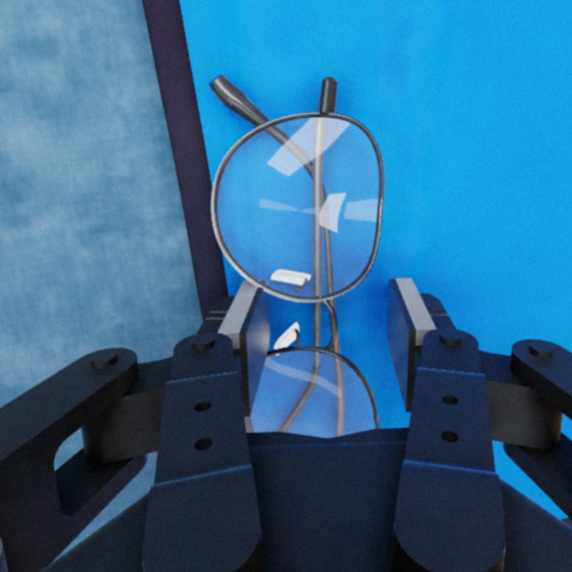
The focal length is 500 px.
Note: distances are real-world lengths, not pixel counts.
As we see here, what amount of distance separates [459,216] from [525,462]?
7.9cm

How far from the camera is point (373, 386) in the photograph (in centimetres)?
18.3

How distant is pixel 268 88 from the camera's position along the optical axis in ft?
0.435

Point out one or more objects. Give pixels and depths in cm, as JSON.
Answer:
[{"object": "eyeglasses", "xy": [332, 200], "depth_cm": 13.0}]

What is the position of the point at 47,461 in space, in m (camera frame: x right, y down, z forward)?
(-0.038, 0.028, 0.094)

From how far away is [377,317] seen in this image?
0.170m

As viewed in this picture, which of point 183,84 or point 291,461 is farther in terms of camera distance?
point 183,84

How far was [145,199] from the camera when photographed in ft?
0.482

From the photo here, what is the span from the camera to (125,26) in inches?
4.96

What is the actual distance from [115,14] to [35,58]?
0.073 ft

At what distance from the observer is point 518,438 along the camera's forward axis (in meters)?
0.106

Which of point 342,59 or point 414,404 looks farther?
point 342,59

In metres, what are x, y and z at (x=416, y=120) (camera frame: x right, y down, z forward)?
(0.039, -0.049, 0.140)

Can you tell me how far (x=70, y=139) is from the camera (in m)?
0.138

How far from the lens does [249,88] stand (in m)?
0.132

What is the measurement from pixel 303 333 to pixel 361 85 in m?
0.080

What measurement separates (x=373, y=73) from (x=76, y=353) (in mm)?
121

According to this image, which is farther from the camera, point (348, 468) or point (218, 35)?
point (218, 35)
